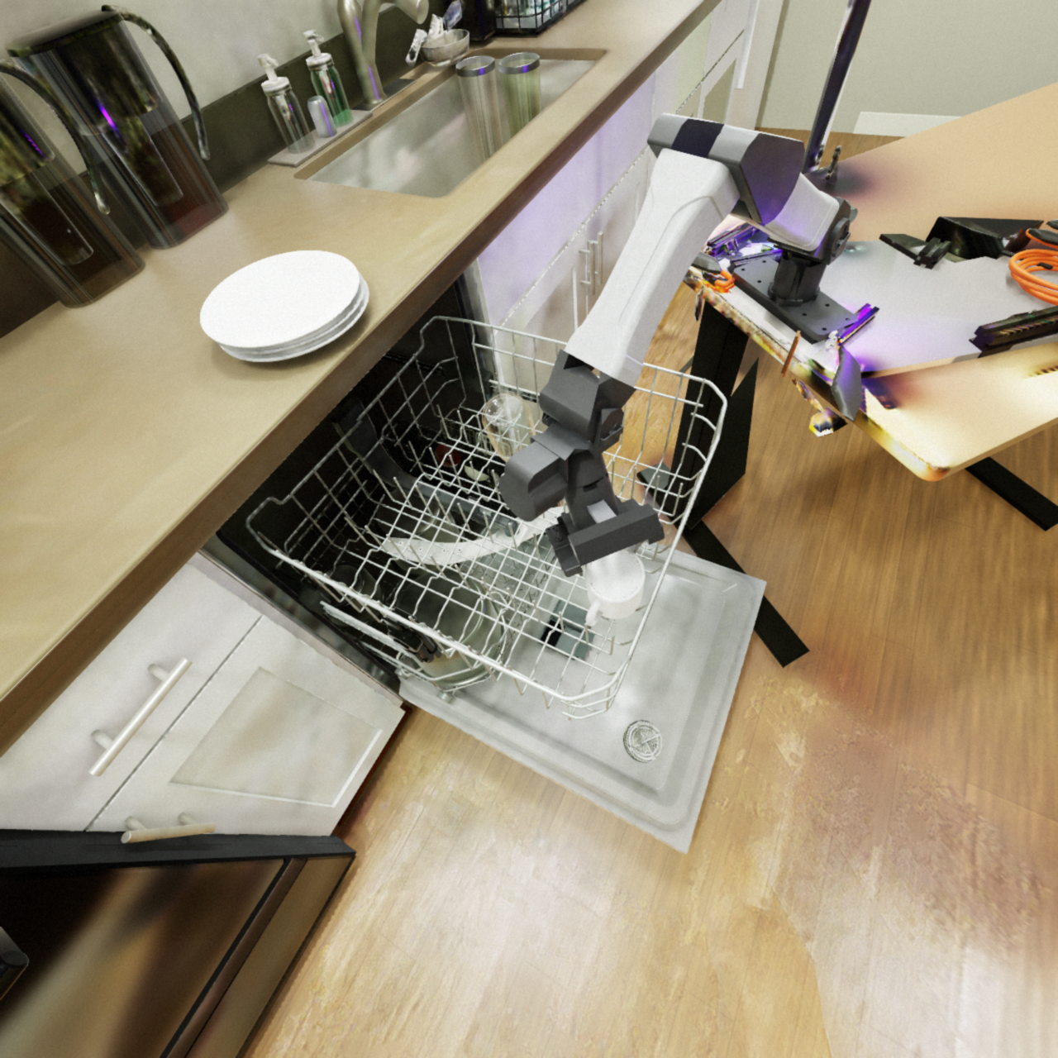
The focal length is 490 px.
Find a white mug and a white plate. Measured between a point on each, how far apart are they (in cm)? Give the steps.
White mug: at (626, 569), depth ≈ 64.5 cm
White plate: at (247, 300), depth ≈ 65.3 cm
Difference across the image ≈ 61.7 cm
Depth difference = 65.3 − 64.5 = 0.8 cm
Total distance = √(difference across the image² + depth difference²) = √(61.7² + 0.8²) = 61.7 cm
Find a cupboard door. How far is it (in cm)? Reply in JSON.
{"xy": [288, 735], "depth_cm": 82.1}
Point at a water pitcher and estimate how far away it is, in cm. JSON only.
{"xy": [60, 230], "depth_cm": 69.6}
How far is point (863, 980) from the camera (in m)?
0.92
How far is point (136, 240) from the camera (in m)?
0.84
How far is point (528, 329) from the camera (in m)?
1.07
